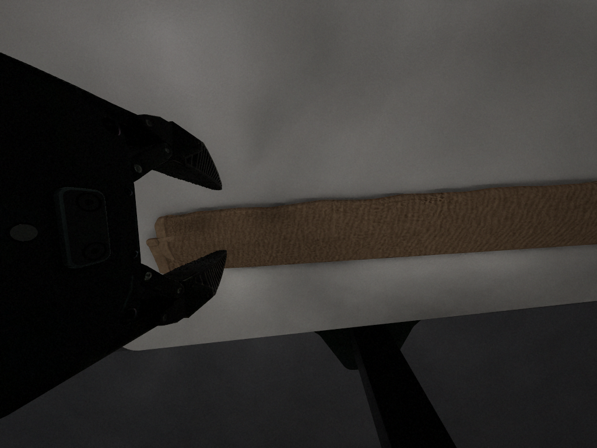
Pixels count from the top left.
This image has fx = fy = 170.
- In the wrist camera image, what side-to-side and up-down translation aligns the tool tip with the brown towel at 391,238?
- right: 20.6 cm, down: 2.4 cm
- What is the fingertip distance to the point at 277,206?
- about 6.8 cm
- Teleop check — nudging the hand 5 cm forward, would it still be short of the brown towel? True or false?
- false
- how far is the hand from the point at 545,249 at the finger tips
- about 43.6 cm
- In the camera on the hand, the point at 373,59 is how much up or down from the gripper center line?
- up: 18.3 cm
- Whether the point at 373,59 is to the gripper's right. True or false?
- true
